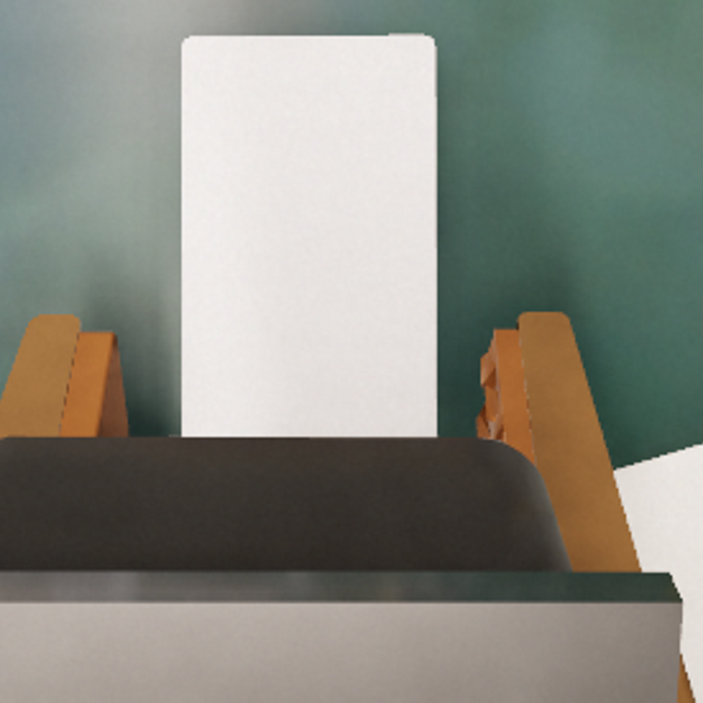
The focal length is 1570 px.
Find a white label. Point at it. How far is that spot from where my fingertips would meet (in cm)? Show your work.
Where the fingertips would meet: pixel (300, 378), depth ≈ 13.6 cm
White label: pixel (351, 277), depth ≈ 14.8 cm
Forward = object depth - fingertip depth = 14.8 - 13.6 = 1.2 cm
Right of the fingertips ≈ 0.4 cm
Down from the fingertips ≈ -0.9 cm
Straight-line distance = √(forward² + right² + down²) = √(1.2² + 0.4² + (-0.9)²) = 1.6 cm
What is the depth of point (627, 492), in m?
0.148
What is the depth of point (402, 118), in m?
0.148
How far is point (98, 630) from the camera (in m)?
0.044
